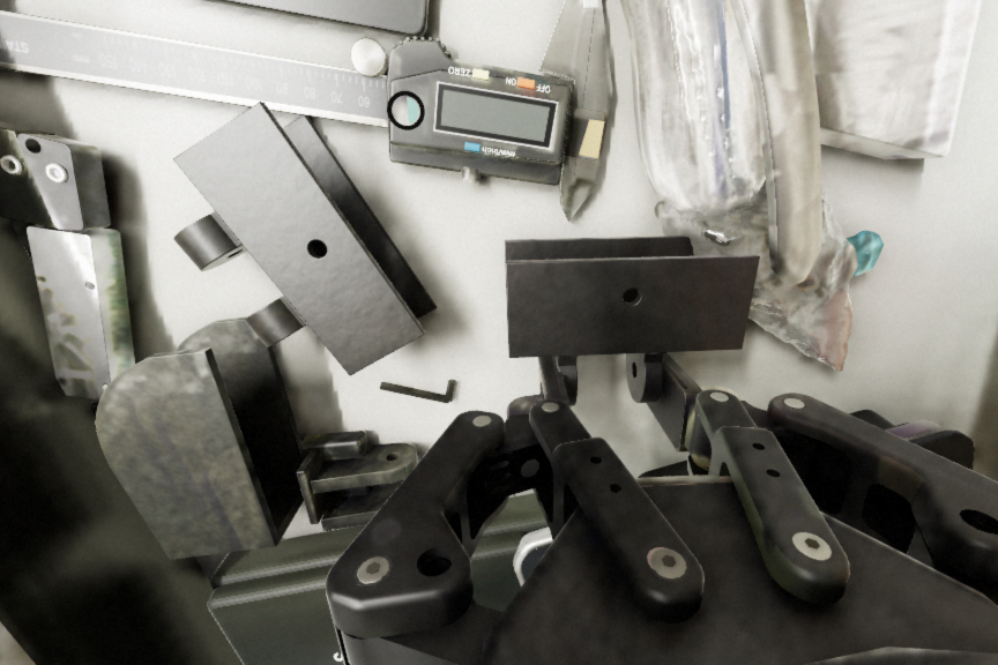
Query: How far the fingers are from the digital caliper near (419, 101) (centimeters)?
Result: 11.3 centimetres
